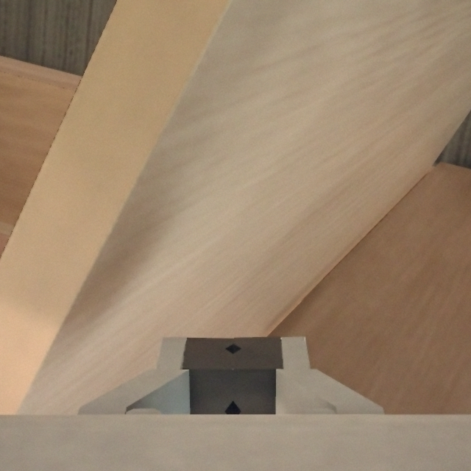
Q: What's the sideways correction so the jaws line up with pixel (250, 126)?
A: Right 3 mm.
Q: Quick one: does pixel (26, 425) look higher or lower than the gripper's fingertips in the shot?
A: Lower.
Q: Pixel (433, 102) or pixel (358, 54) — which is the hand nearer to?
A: Pixel (358, 54).
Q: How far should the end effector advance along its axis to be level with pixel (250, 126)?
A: Roughly 33 mm.
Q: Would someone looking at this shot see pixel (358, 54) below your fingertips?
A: No.
